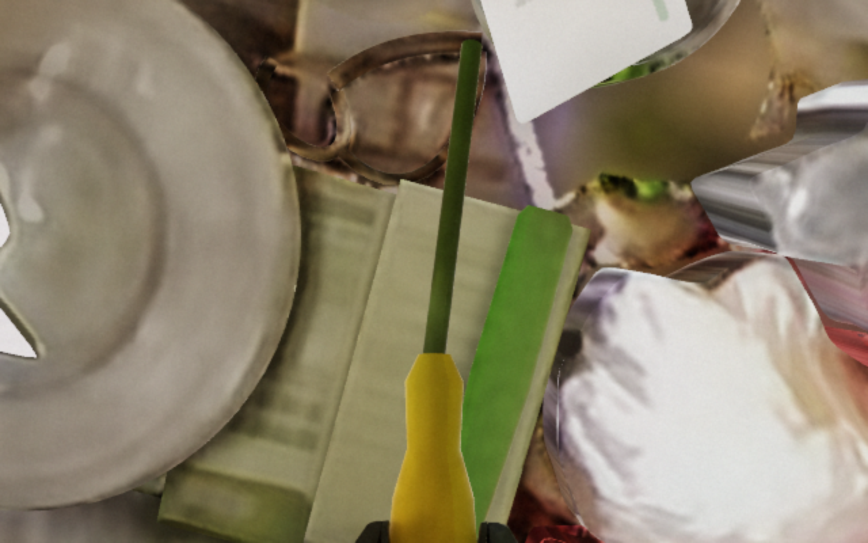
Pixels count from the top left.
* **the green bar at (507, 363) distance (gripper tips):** 7.5 centimetres
